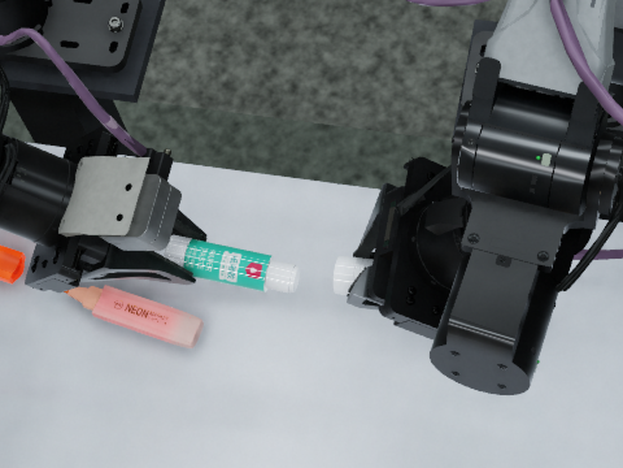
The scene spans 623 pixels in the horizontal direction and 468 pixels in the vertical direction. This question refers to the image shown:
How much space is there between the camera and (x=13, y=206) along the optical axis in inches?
39.40

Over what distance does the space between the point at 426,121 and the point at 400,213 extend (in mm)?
987

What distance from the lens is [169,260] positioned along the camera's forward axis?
41.48 inches

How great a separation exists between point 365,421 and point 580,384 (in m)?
0.151

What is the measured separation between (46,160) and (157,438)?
0.231 metres

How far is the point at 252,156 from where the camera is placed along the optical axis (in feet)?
6.355

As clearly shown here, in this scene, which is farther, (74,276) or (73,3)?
(73,3)

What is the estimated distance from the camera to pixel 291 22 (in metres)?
2.007

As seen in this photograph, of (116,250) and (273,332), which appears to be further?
(273,332)

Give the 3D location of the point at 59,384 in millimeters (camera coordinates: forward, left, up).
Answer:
(1158, 182, -108)

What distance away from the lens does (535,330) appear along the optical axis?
2.815 ft

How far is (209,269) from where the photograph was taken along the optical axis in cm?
106.9

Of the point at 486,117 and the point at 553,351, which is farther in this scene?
the point at 553,351

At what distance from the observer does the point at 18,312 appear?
118.5 cm

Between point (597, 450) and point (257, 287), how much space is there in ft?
0.842

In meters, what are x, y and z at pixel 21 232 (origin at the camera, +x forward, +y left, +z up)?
(1.018, 0.184, 0.001)

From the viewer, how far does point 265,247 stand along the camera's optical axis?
46.64 inches
